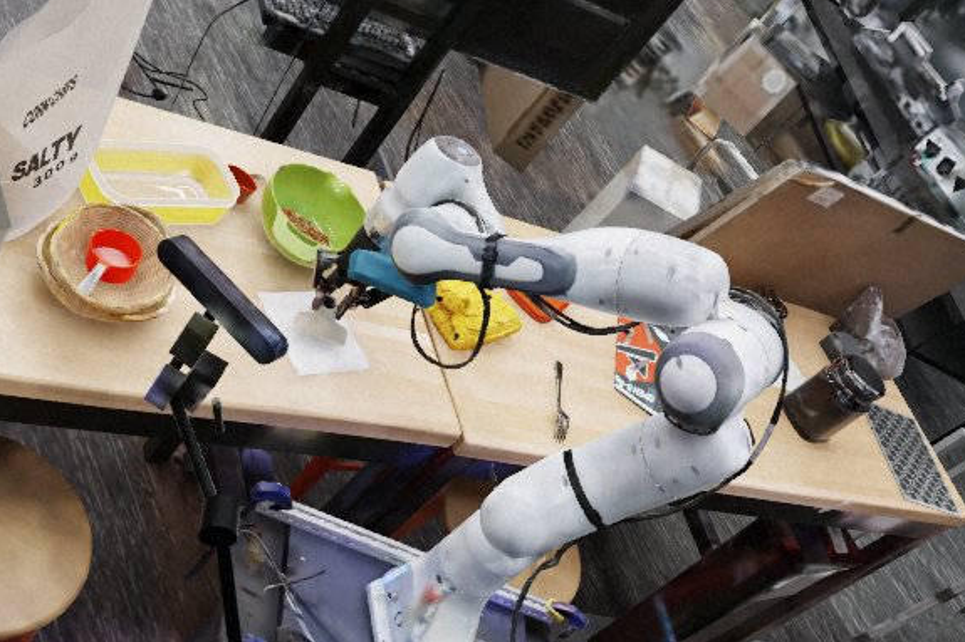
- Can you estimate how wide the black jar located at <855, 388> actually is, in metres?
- 0.13 metres, roughly.
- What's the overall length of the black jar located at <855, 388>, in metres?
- It measures roughly 0.20 metres.
